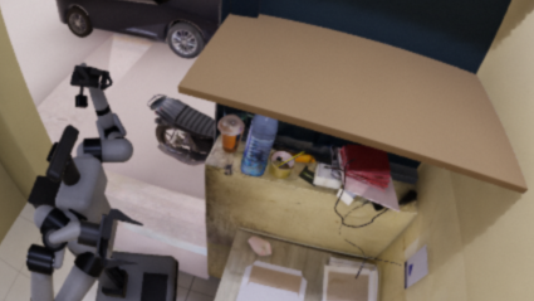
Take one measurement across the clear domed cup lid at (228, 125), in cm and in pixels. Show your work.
True span ≈ 9.0 cm
Edges: (217, 125), (244, 125)
Span in the image = 244 - 217 = 27 px
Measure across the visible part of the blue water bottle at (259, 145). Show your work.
True span ≈ 8.0 cm
Edges: (246, 142), (271, 149)
Span in the image = √((271 - 246)² + (149 - 142)²) = 26 px
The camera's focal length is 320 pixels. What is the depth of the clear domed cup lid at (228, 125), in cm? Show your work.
Distance from the camera = focal length · true span / span in the image = 320 · 9.0 / 27 = 106.7 cm
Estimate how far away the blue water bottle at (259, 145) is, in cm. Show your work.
Distance from the camera = focal length · true span / span in the image = 320 · 8.0 / 26 = 98.5 cm
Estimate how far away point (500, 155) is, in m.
0.53
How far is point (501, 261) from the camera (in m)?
0.48
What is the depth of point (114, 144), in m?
1.00
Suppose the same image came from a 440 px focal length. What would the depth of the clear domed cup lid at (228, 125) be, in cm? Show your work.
Distance from the camera = focal length · true span / span in the image = 440 · 9.0 / 27 = 146.7 cm
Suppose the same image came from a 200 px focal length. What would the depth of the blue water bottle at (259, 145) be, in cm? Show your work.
Distance from the camera = focal length · true span / span in the image = 200 · 8.0 / 26 = 61.5 cm
